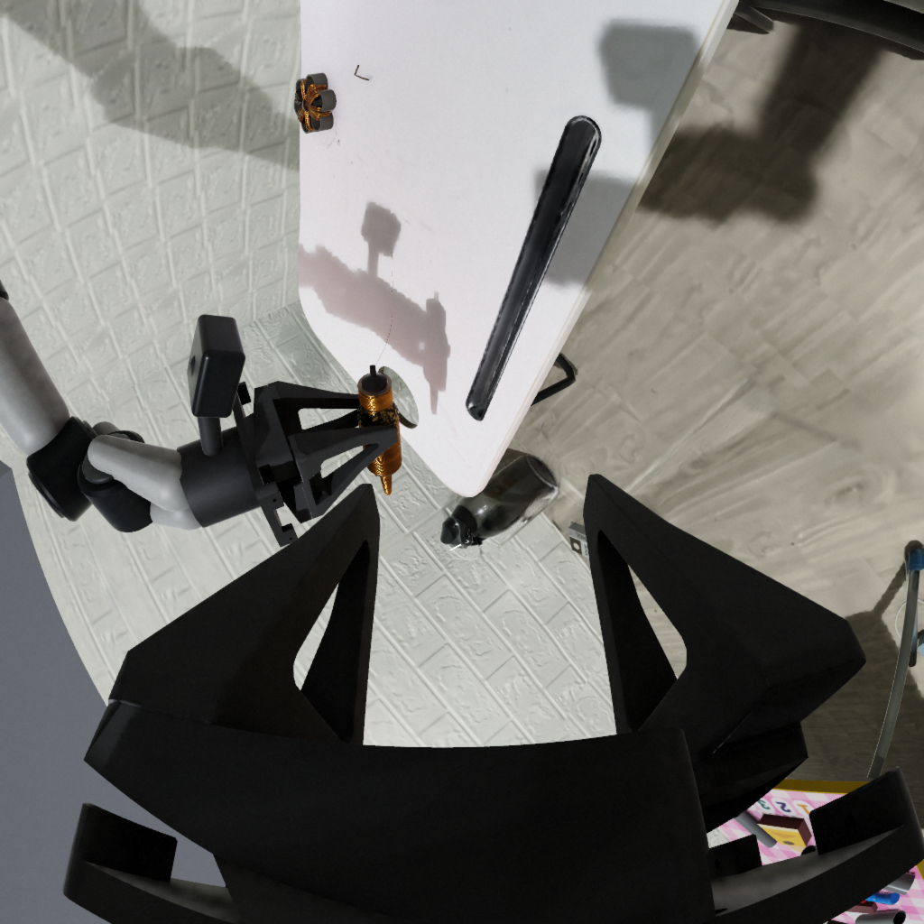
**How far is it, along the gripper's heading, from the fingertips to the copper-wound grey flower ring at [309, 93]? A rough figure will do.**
Looks like 35 cm.

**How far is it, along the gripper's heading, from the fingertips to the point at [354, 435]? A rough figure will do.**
Looks like 15 cm.

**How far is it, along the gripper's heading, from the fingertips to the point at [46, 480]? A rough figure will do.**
Looks like 9 cm.

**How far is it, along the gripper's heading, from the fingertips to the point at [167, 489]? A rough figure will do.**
Looks like 9 cm.

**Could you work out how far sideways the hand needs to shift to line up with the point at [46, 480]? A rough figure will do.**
Roughly 29 cm left.

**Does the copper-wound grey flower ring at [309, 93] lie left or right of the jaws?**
Hmm, left.

